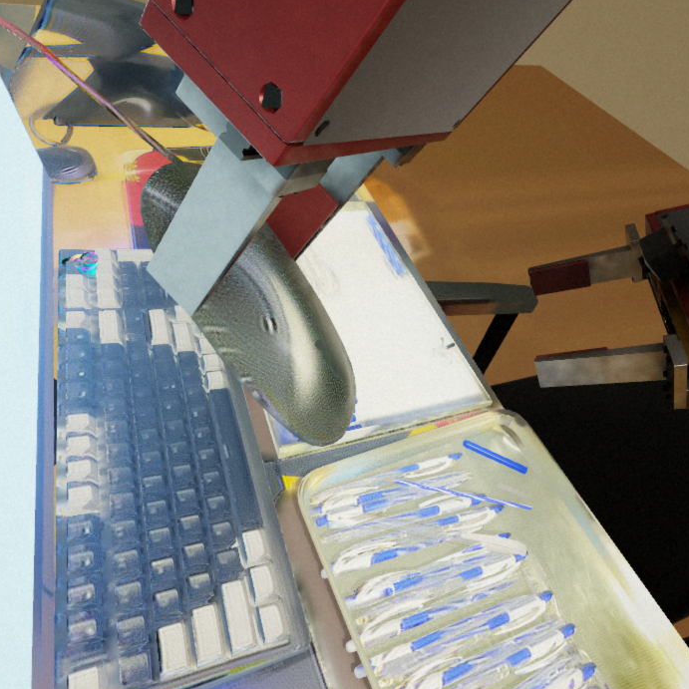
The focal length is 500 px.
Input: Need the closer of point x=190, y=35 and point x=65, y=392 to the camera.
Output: point x=190, y=35
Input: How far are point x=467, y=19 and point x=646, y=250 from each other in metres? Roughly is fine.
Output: 0.24
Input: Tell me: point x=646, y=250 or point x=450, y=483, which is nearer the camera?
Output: point x=646, y=250
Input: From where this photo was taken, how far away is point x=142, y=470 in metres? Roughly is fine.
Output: 0.34
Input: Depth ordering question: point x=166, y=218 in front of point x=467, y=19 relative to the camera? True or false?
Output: false
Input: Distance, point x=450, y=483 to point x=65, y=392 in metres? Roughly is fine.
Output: 0.30
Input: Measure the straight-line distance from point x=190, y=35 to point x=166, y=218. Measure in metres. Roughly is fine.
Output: 0.10
